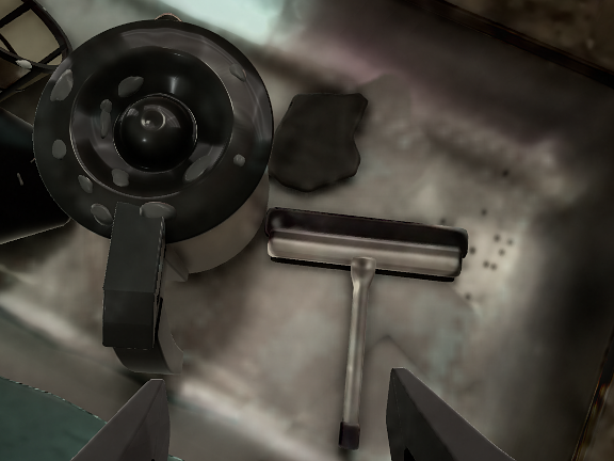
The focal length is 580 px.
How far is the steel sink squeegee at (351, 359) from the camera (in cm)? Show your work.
True size: about 16.2 cm
Opposite edges: (342, 448), (368, 217)
Size in pixels = sqrt((368 - 342)^2 + (448 - 217)^2) = 232 px
Distance = focal length * true size / size in pixels = 580 * 16.2 / 232 = 40.5 cm
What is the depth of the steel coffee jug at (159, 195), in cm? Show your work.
True size: about 10.7 cm
Opposite edges: (80, 225), (270, 154)
Size in pixels = sqrt((270 - 80)^2 + (225 - 154)^2) = 203 px
Distance = focal length * true size / size in pixels = 580 * 10.7 / 203 = 30.6 cm
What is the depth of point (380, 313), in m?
0.423
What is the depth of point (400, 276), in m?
0.429
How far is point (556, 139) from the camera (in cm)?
41.1
